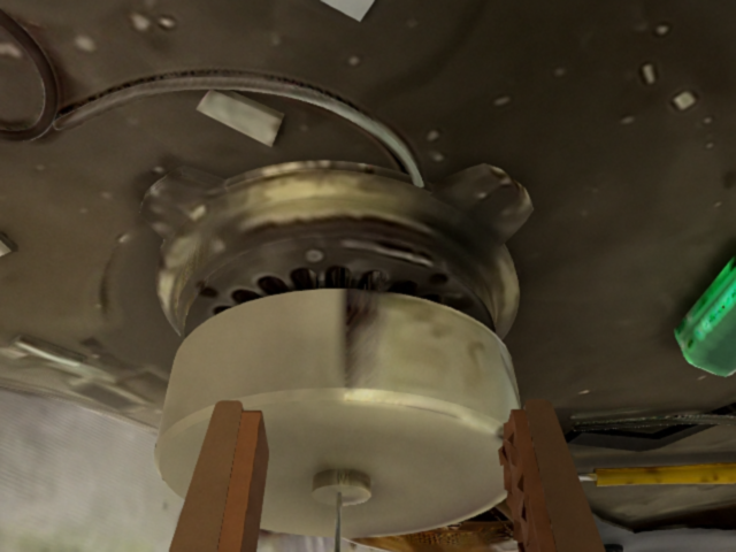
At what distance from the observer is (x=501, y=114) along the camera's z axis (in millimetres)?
165

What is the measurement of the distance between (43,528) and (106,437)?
0.048m

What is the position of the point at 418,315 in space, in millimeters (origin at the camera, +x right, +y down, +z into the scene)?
(13, 10, 166)

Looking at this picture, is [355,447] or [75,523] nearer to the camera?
[355,447]

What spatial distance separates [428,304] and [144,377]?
146mm

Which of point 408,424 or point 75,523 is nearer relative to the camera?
point 408,424

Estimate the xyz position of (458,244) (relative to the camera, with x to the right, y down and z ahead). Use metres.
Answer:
(0.026, -0.009, 0.191)

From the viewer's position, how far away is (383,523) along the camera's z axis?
21.5cm

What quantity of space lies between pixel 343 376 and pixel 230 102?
71 millimetres

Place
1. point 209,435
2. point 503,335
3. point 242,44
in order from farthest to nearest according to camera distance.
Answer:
point 503,335 > point 242,44 > point 209,435

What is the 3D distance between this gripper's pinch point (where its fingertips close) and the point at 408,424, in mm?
53

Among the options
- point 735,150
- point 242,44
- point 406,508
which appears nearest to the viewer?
point 242,44

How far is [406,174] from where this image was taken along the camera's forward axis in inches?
7.12

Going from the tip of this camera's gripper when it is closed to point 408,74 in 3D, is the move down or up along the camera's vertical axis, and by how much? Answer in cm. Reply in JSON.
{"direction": "up", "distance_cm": 7.3}

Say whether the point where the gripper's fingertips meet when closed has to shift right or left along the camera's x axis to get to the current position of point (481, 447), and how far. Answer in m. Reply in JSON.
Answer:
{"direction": "right", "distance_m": 0.027}

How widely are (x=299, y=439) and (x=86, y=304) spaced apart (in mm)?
104

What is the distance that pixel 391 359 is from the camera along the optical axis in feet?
0.510

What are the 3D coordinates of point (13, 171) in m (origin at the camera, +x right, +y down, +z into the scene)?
(-0.097, -0.028, 0.180)

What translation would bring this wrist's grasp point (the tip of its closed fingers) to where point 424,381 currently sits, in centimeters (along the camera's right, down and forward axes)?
(1.1, -0.1, 4.7)

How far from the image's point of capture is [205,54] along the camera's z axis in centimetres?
15.2

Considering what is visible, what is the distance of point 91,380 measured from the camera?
269mm

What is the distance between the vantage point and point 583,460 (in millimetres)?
327

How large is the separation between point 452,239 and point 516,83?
0.160ft

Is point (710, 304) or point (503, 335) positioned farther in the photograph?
point (503, 335)

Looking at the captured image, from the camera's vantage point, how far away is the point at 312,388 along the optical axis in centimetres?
14.9

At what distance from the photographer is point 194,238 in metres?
0.191

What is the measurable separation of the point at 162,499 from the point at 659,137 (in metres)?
0.266
